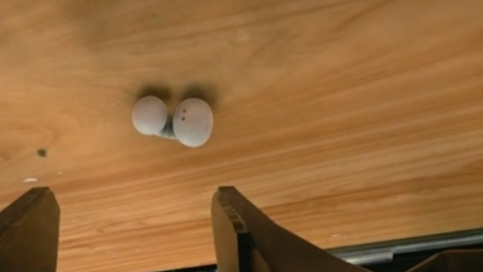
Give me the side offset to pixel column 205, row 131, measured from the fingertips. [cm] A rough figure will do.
right: 2 cm
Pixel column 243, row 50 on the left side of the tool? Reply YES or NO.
NO
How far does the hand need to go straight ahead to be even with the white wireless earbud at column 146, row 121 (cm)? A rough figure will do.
3 cm
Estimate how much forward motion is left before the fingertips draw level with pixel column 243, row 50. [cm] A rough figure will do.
4 cm
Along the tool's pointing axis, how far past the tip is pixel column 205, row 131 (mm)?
30 mm
